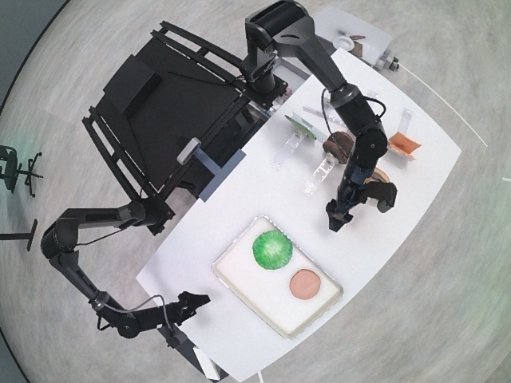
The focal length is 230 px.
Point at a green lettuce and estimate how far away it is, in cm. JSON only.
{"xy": [278, 249], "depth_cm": 65.0}
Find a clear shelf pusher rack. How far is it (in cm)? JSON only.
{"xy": [320, 171], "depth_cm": 66.3}
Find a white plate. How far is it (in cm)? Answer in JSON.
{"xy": [341, 42], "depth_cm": 112.7}
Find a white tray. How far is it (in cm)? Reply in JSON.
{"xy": [284, 316], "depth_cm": 64.8}
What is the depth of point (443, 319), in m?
1.094
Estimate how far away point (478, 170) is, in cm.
112.9
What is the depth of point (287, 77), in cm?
148.9
